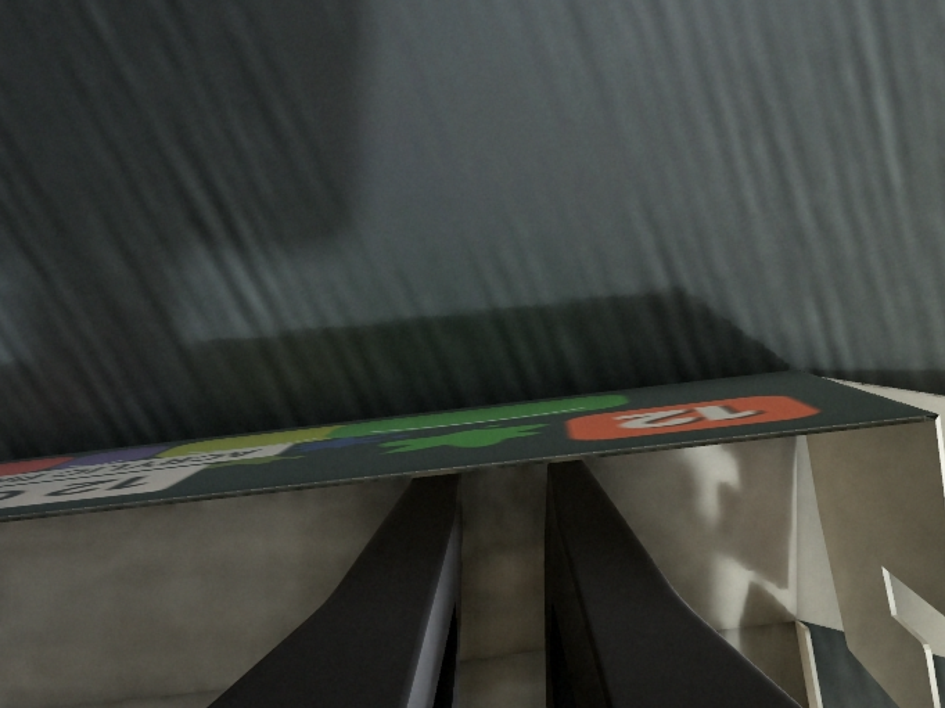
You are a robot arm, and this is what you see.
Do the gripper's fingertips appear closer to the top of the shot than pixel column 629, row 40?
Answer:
No.
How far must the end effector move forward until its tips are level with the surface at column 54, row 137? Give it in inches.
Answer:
It's 0.3in.
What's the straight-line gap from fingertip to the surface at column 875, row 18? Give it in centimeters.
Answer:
Estimated at 5.8cm.
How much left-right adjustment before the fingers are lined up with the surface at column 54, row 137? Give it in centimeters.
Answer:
I'd say 3.9cm to the left.
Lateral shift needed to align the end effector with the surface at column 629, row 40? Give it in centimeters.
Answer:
Around 1.2cm to the right.
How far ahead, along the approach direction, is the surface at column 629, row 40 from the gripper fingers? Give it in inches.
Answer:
The surface at column 629, row 40: 0.4in.
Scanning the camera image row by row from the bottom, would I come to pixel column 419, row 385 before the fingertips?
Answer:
No.
